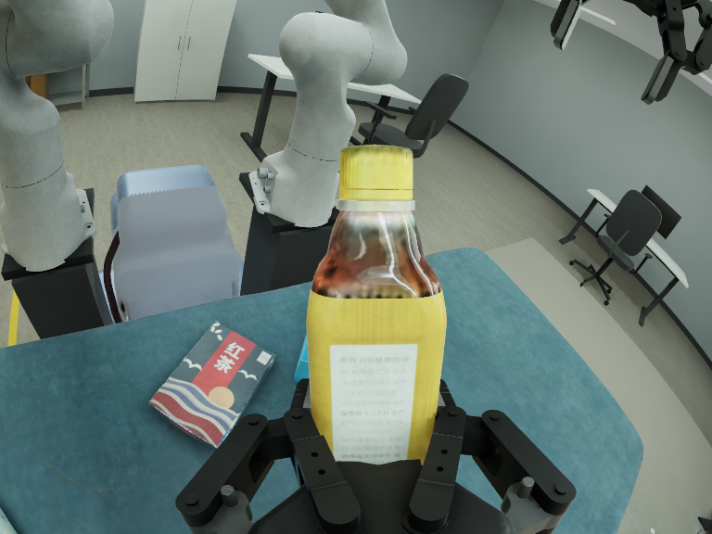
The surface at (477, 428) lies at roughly 0.128 meters from the camera.
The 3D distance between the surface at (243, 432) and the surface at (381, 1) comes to 0.602 meters.
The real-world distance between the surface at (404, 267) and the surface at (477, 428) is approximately 0.078 meters.
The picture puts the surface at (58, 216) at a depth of 0.354 meters.
